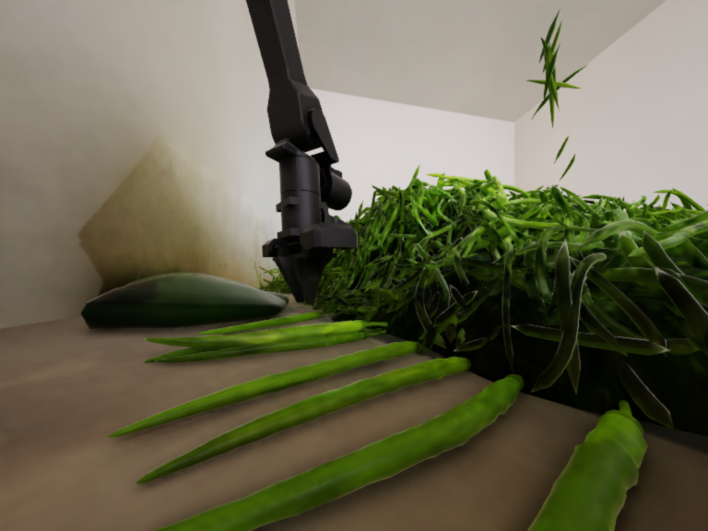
Looking through the camera, the long green vegetable @ (229,330) is about 33.5 cm away.
Comparing the point at (333,478) and the point at (698,384), the smaller distance from the camera belongs to the point at (333,478).
In the real scene, the point at (333,478) and the long green vegetable @ (229,330) are separated by 30.4 cm, point to point.
The scene depth at the point at (645,278) is 20.3 cm.
